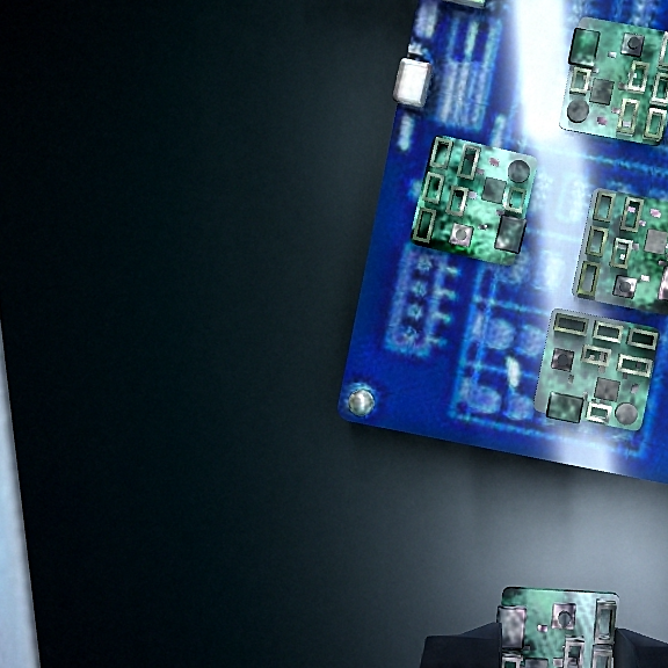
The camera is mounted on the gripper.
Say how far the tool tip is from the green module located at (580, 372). 5.9cm.
